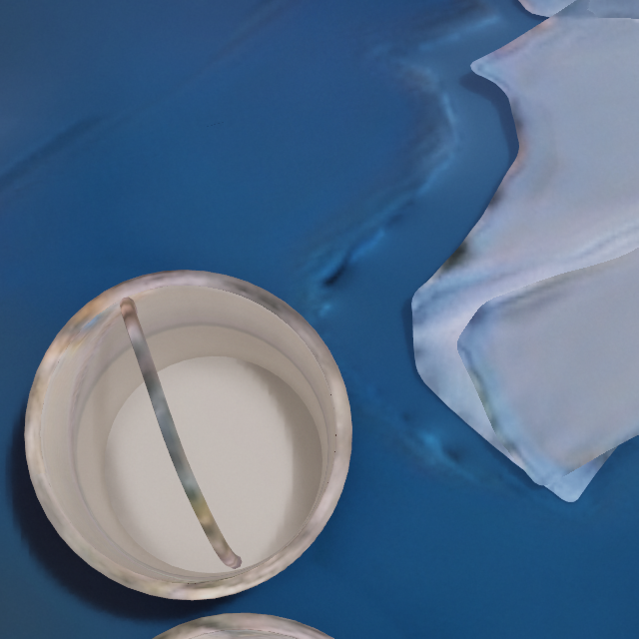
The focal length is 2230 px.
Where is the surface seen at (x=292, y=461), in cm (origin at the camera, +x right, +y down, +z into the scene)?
(-0.7, 3.4, 52.9)

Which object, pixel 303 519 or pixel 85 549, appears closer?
pixel 85 549

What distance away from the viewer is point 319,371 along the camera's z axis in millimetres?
475

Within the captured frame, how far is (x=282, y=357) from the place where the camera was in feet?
1.667

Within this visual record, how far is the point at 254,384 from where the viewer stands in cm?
53.2

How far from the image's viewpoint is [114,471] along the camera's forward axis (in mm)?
529

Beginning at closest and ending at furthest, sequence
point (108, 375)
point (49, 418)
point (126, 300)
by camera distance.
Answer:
point (126, 300) < point (49, 418) < point (108, 375)

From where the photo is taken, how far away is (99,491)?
518mm

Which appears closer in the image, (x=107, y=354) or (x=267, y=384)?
(x=107, y=354)

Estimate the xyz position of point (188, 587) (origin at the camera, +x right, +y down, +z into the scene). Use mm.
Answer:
(-27, 55, 460)

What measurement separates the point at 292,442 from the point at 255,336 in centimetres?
3.7

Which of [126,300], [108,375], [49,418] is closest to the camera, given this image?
[126,300]

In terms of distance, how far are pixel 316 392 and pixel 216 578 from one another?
0.158 ft

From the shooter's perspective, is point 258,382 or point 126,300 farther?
point 258,382

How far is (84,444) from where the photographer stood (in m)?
0.508

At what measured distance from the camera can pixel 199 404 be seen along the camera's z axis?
0.532 m

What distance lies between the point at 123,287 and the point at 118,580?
2.44 inches

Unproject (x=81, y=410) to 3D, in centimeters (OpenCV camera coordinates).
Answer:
(-5.4, 2.1, 50.0)

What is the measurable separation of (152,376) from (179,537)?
111mm

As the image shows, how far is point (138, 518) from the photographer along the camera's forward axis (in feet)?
1.730

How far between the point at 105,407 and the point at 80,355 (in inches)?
1.55

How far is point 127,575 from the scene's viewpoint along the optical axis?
1.512 feet

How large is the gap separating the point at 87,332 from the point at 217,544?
0.065 meters
